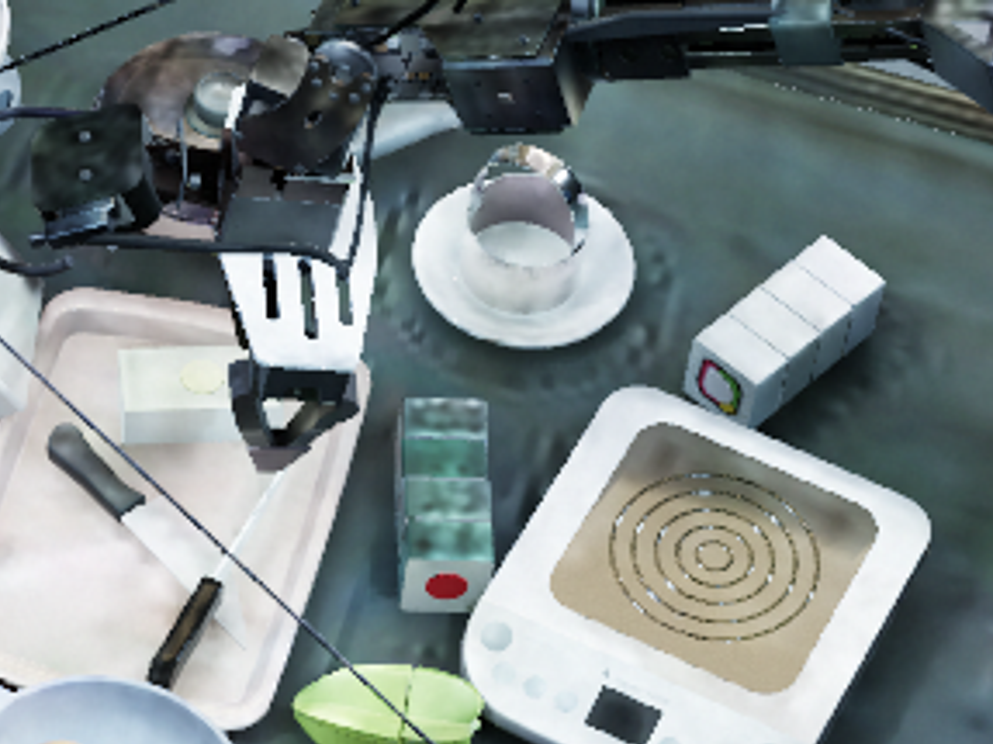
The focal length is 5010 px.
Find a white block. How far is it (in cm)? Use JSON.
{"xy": [766, 313], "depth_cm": 220.3}
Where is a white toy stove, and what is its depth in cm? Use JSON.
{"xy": [738, 645], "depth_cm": 210.2}
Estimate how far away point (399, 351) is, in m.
2.23
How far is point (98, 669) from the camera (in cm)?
211.4
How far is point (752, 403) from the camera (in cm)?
219.0
